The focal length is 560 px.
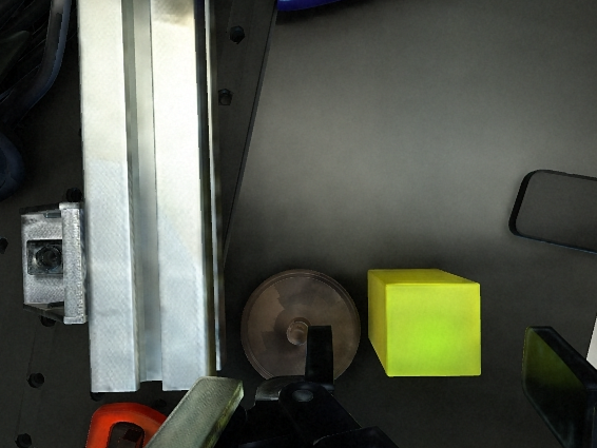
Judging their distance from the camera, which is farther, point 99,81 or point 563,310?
point 563,310

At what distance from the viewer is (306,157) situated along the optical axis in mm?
237

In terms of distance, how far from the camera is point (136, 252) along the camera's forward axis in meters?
0.196

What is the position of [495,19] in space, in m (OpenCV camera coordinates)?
(0.082, -0.085, 0.235)

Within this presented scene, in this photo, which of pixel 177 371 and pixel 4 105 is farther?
pixel 4 105

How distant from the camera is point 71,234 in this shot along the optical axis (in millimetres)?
183

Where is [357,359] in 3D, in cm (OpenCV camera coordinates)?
(2.5, 5.8, 23.6)

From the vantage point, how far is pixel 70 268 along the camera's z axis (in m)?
0.183

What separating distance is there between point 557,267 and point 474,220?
40 millimetres

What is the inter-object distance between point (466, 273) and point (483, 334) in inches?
1.06

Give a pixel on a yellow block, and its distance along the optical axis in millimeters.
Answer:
(419, 324), 175 millimeters

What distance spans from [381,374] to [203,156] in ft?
0.392

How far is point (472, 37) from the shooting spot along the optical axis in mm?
235

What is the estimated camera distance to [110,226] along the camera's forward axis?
0.185 meters

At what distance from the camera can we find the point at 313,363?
141mm

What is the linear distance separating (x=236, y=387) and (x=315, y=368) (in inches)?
1.11

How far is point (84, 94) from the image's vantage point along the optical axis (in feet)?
0.608

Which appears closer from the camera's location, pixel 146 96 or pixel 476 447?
pixel 146 96
